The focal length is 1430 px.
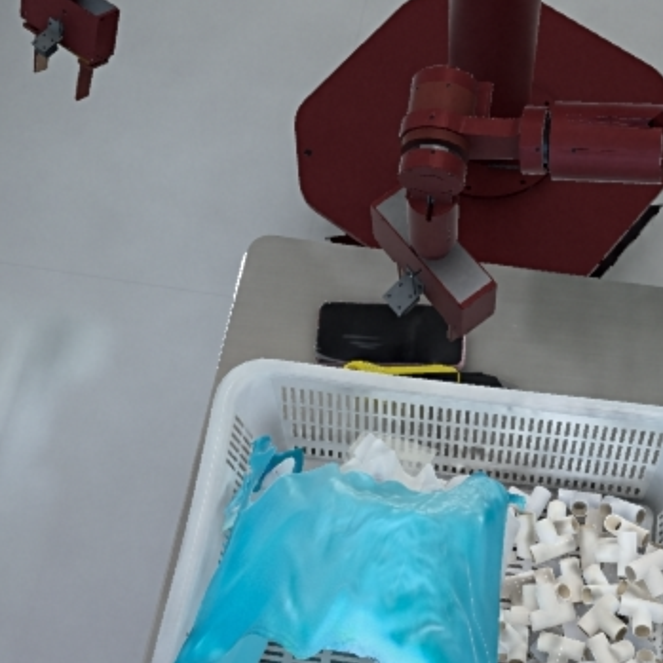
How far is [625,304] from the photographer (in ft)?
5.142

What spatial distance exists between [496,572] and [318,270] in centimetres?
46.0

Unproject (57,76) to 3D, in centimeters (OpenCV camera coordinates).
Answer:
(-51.9, -48.4, 271.8)

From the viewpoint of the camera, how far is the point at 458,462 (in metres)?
1.460

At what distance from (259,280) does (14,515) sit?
890 mm

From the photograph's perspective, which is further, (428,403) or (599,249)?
(599,249)

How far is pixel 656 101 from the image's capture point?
91.75 inches

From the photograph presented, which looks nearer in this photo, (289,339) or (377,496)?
(377,496)

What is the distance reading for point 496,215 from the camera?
2246 mm

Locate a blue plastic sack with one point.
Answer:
[430,584]

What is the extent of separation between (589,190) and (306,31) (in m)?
0.750

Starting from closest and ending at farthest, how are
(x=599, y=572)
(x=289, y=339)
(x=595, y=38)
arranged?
(x=599, y=572)
(x=289, y=339)
(x=595, y=38)

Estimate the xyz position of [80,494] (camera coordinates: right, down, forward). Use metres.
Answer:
(-0.404, 0.263, 2.316)

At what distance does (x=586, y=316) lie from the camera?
1564 millimetres

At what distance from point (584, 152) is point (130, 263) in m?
1.447

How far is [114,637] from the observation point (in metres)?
2.203

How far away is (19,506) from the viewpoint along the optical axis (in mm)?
2313

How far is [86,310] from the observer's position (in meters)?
2.475
